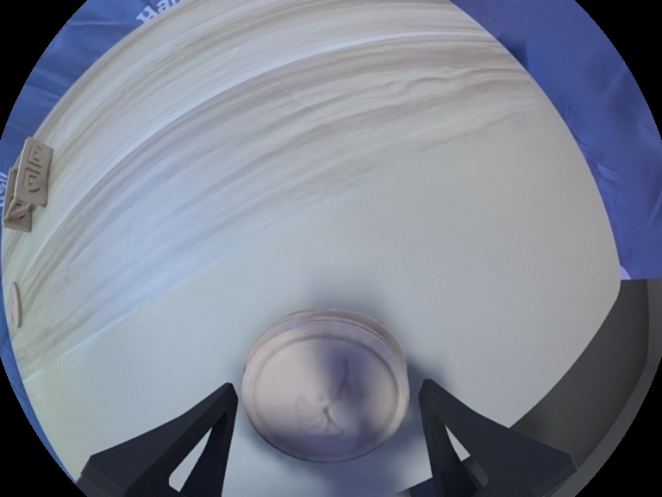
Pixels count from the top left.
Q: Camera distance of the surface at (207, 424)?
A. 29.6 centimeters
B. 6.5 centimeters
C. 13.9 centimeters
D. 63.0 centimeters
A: B. 6.5 centimeters
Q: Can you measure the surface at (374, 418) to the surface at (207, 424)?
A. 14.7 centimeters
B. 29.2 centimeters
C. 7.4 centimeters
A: C. 7.4 centimeters
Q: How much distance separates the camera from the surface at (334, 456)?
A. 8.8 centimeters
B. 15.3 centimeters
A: A. 8.8 centimeters
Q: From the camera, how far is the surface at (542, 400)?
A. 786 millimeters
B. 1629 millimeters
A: A. 786 millimeters
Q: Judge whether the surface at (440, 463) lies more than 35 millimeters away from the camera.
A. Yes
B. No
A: A. Yes
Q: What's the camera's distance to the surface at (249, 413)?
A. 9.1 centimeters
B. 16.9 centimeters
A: A. 9.1 centimeters
